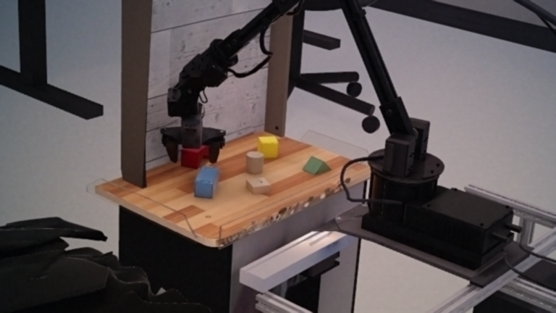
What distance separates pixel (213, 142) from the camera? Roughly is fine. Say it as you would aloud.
One hundred sixty-one centimetres.

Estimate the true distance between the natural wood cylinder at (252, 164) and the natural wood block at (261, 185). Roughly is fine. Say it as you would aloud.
Eight centimetres.

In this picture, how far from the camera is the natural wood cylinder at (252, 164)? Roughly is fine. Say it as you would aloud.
One hundred sixty-four centimetres.

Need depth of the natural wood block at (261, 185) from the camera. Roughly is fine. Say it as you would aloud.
One hundred fifty-eight centimetres.

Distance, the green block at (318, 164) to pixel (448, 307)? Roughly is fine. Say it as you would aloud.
Forty-five centimetres.

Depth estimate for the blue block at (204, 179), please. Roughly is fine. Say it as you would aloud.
One hundred fifty-five centimetres.

